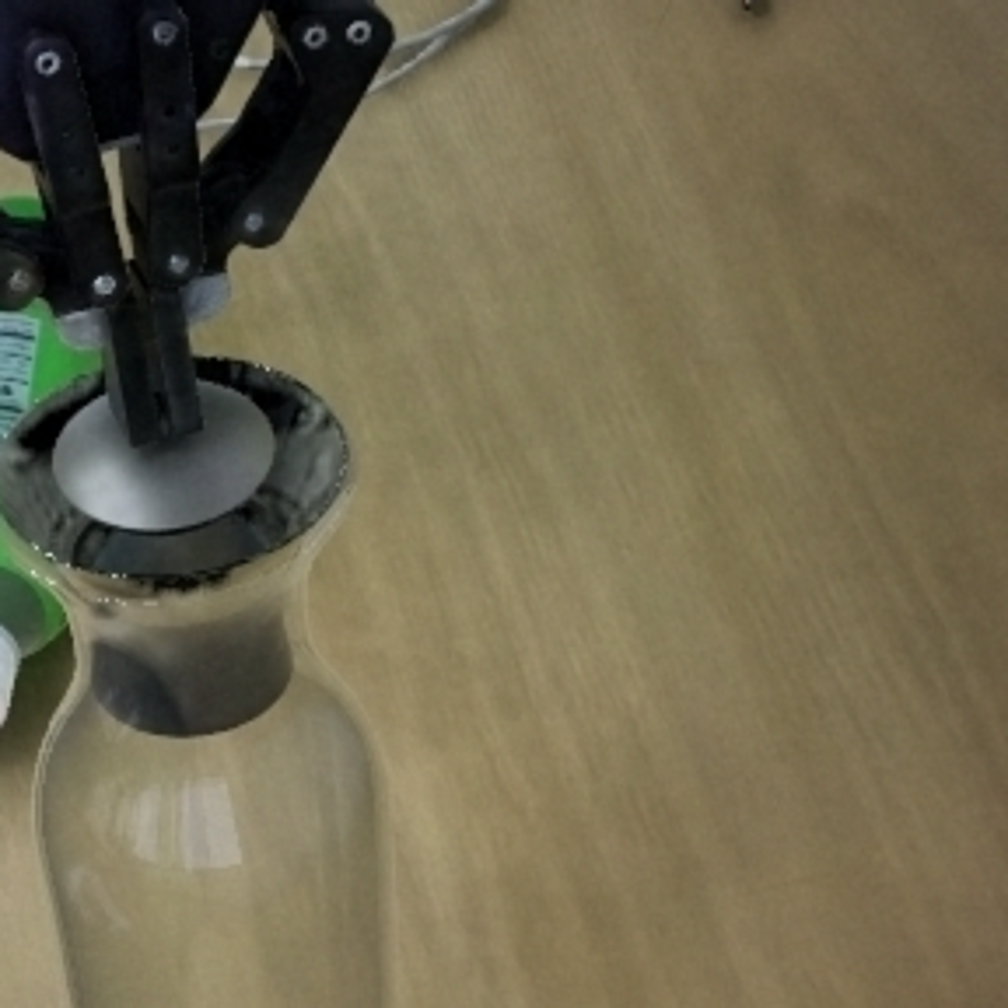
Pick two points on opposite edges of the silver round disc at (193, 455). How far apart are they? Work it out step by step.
Physical size: about 5.0 cm
Endpoints: (56, 477), (276, 443)
Size in pixels = sqrt((276 - 56)^2 + (477 - 443)^2) = 223 px
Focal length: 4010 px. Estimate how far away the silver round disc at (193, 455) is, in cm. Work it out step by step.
Depth = focal length * physical size / size in pixels = 4010 * 5.0 / 223 = 89.9 cm
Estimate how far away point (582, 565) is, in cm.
124.5
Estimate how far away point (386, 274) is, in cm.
136.5
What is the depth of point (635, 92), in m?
1.429
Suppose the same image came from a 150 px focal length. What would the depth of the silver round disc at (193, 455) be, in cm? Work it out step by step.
Depth = focal length * physical size / size in pixels = 150 * 5.0 / 223 = 3.4 cm
